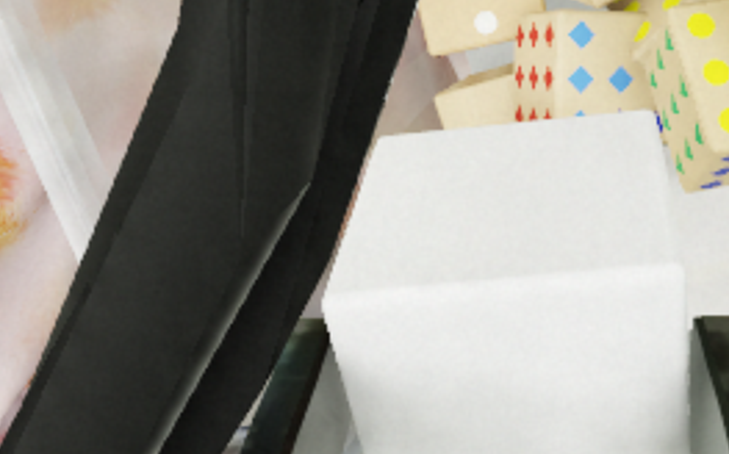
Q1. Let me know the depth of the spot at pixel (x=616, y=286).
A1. 0.13m

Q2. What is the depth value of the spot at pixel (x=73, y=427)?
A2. 0.02m

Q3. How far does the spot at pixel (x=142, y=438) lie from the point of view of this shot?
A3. 0.02m

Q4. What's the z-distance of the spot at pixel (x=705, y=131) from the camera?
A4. 0.31m

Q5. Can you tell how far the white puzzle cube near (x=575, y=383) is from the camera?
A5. 0.15m

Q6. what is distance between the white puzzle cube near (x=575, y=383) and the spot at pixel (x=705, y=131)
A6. 0.19m

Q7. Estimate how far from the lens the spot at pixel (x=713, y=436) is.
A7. 0.13m

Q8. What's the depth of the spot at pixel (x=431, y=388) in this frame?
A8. 0.15m

